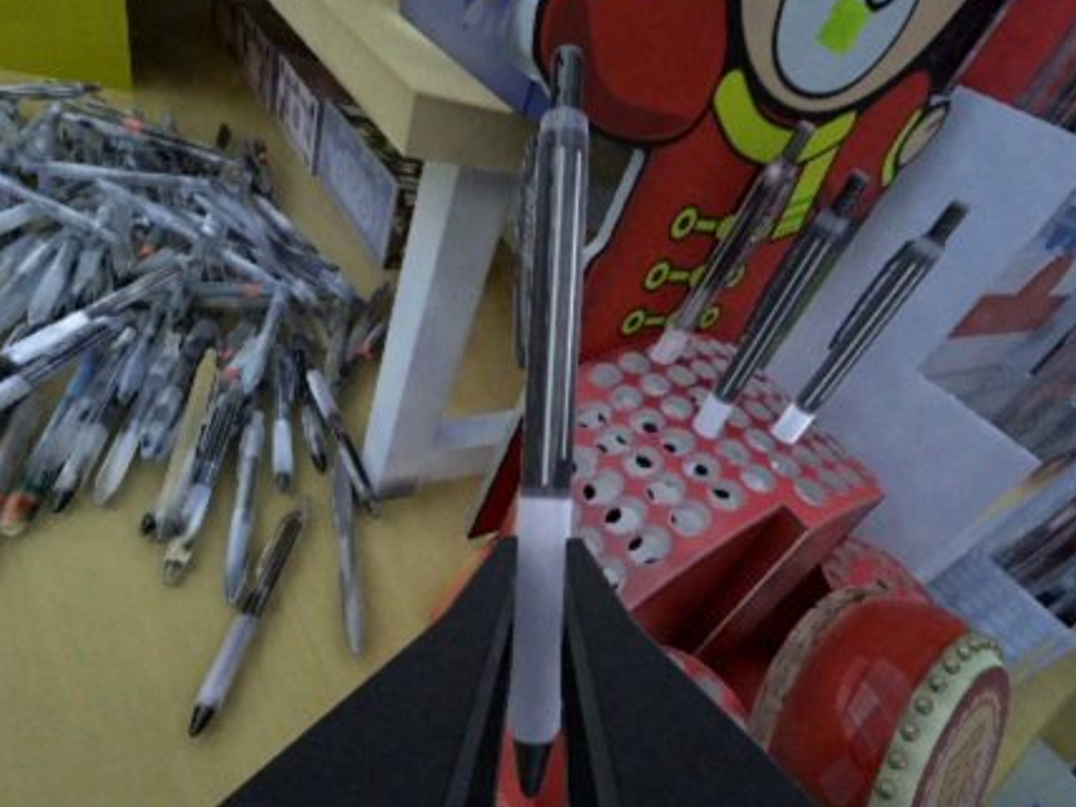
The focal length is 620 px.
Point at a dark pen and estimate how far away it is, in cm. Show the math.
Location: (541, 551)
Edge pixels: (524, 796), (559, 48)
Span in pixels = sqrt((559 - 524)^2 + (796 - 48)^2) = 749 px
True span ≈ 14.2 cm
Depth = focal length * true span / span in pixels = 620 * 14.2 / 749 = 11.8 cm
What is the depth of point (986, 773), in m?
0.253
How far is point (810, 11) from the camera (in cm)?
20.1
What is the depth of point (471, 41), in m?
0.234
